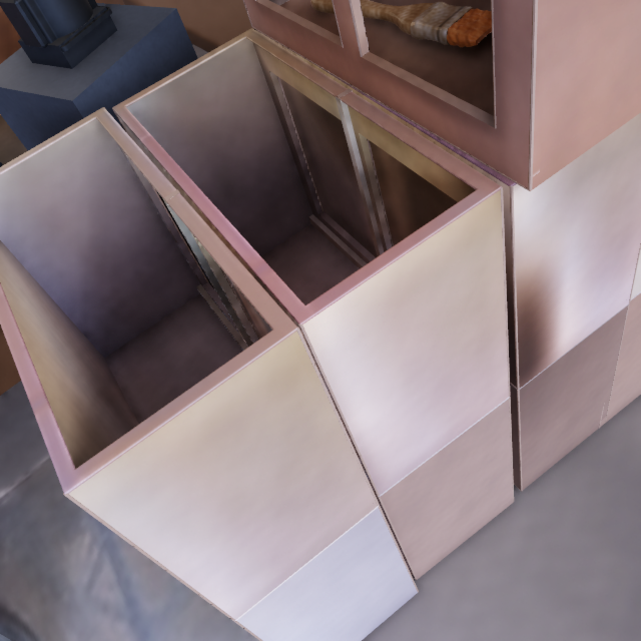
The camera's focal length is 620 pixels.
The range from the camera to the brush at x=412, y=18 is 377 millimeters.
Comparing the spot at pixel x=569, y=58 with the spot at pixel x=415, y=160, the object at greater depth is the spot at pixel x=415, y=160.
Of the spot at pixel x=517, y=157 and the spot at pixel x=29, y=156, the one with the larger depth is the spot at pixel x=29, y=156.
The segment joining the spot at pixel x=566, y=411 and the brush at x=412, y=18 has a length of 345 millimeters.
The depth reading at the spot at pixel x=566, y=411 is 535 millimeters.
